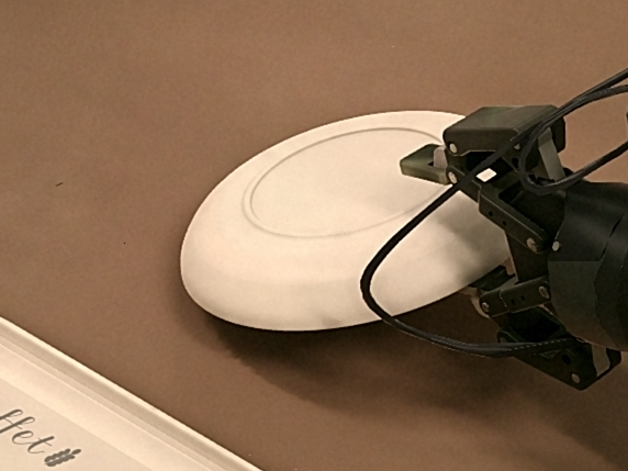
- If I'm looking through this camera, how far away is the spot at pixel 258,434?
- about 111.2 centimetres
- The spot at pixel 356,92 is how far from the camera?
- about 129.8 centimetres
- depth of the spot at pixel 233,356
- about 115.1 centimetres
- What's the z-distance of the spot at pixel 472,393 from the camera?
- about 112.7 centimetres
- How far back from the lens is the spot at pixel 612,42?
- about 132.4 centimetres
